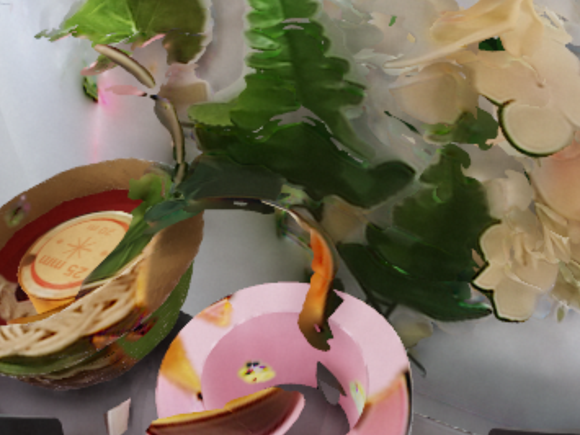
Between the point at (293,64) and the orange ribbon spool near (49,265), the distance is 12.7 cm.
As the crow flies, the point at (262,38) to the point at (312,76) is 2.3 cm.
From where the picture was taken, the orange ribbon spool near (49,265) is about 13.7 cm away.
